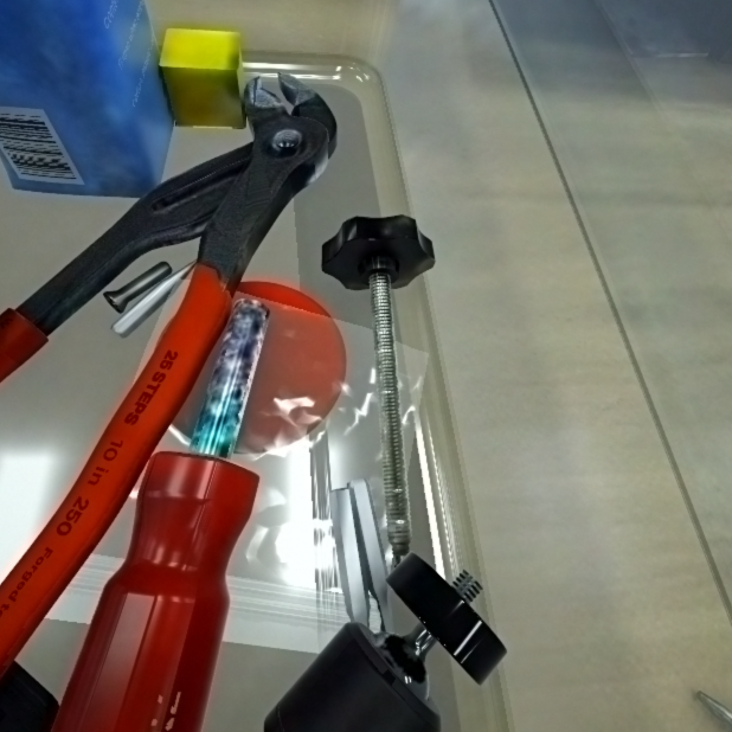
### Distance of the small yellow block at (194, 85) from the lens in meters?
around 0.179 m

### what is distance of the red disc at (291, 294) to the camera
[meters]
around 0.156 m

### Find the distance between the red disc at (291, 294) and the small yellow block at (194, 85). [meters]
around 0.095 m

### 0.21 m: is pixel (49, 1) farther than that from the camera? Write 1 for yes and 0 for no.
0

### What's the z-distance of the long thumb screw at (393, 256) from the camera in meters?
around 0.147 m

### how far between pixel (423, 712) and the long thumb screw at (393, 256)
[meters]
around 0.117 m

### What is the direct line distance between pixel (190, 455) and pixel (245, 493) in meters?
around 0.016 m

### Pixel (206, 417) is it farther from camera than pixel (423, 712)? Write 1 for yes and 0 for no.
1

